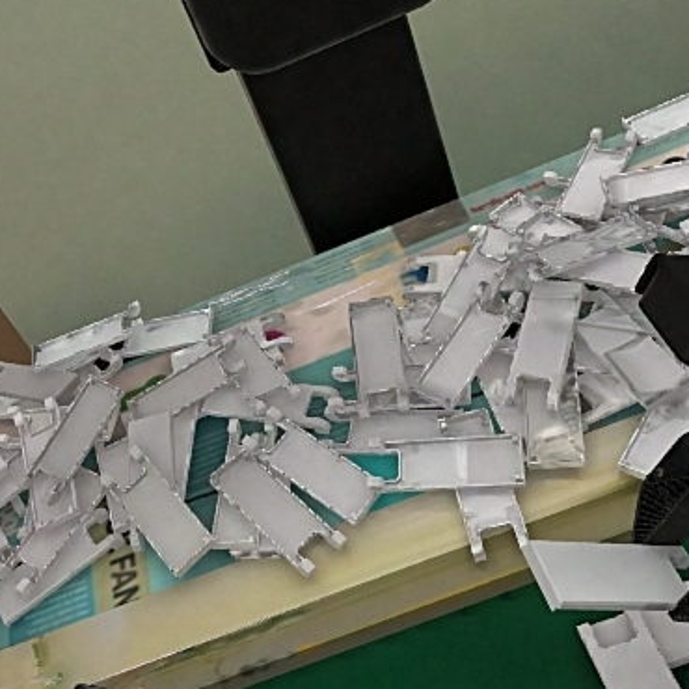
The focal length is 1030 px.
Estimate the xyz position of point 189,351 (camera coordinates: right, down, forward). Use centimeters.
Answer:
(-13.7, 0.6, 90.6)

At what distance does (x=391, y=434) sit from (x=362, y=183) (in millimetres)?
261

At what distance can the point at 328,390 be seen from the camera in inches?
32.94

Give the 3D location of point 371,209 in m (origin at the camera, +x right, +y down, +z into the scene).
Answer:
(0.025, -0.128, 0.975)

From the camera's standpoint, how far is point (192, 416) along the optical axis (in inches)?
33.65

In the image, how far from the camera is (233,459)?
2.594ft

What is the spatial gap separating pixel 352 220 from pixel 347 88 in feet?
0.478

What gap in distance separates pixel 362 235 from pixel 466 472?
0.315 metres

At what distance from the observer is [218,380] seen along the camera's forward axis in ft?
2.791

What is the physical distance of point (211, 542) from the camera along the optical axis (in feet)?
2.475

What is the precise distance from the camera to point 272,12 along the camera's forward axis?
0.632 meters

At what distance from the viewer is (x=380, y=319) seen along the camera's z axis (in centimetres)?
84.7

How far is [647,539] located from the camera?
23.70 inches
